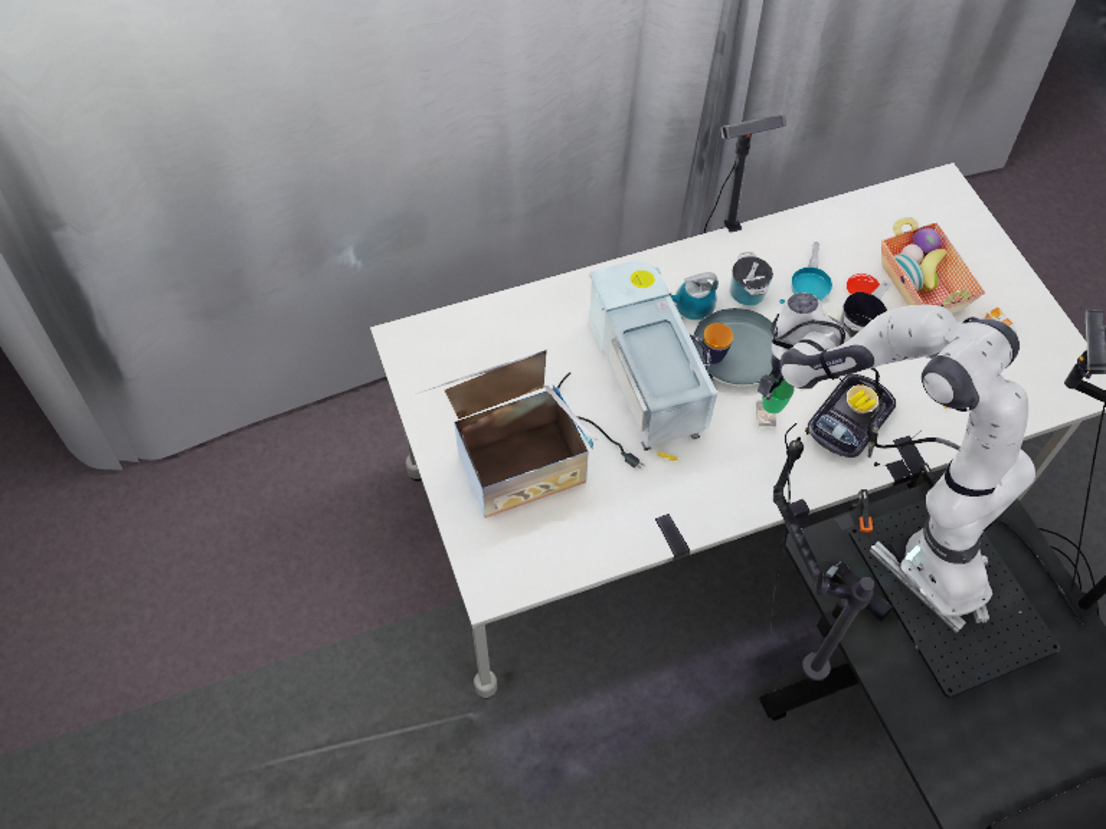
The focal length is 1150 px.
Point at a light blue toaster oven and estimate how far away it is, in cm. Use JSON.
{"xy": [687, 393], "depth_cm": 281.6}
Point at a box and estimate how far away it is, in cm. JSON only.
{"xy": [511, 452], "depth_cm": 295.9}
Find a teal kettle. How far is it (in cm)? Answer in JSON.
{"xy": [689, 302], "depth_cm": 314.2}
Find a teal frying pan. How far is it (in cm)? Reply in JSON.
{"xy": [808, 281], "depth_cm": 325.6}
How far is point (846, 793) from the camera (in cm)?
328.5
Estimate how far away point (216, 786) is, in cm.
328.0
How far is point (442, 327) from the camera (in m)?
3.165
